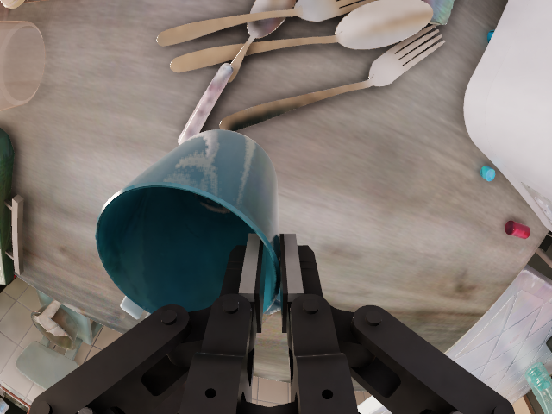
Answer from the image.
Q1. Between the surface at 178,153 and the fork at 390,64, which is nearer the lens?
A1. the surface at 178,153

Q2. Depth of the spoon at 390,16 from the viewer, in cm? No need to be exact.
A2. 16 centimeters

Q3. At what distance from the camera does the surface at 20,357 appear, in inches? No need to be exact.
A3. 33 inches

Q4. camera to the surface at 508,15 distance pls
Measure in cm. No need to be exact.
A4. 14 centimeters

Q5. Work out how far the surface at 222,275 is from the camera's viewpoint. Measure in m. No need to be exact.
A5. 0.16 meters

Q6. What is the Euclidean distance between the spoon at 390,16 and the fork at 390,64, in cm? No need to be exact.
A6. 4 centimeters

